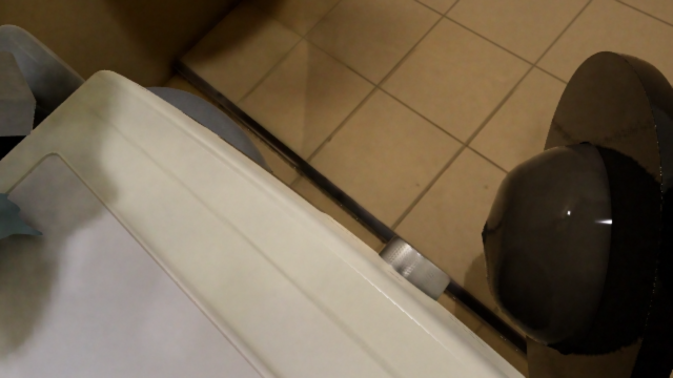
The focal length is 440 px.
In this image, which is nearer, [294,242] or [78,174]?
[294,242]

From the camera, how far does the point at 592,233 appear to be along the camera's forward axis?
50.7 centimetres

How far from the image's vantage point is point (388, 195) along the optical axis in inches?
44.01

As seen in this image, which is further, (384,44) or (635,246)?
(384,44)

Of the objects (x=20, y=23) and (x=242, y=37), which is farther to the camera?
(x=242, y=37)

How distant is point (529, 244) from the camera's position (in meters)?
0.549

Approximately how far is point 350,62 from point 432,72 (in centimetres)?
24.0

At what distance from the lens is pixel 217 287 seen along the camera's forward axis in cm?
27.6

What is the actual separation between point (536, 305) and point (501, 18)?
0.965 metres

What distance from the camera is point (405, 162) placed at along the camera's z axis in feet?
3.747

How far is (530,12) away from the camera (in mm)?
1236

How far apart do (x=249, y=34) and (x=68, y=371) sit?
1.273m

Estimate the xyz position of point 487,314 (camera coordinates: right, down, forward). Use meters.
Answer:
(0.338, 0.281, 0.976)

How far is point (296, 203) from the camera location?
29.4cm

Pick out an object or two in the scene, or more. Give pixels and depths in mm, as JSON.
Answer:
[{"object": "silver control knob", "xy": [398, 258], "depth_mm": 305}]

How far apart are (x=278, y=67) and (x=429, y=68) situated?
45.0cm

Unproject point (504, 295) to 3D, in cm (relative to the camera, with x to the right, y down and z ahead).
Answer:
(23.0, 14.6, 59.7)

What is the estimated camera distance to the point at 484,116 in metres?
1.149
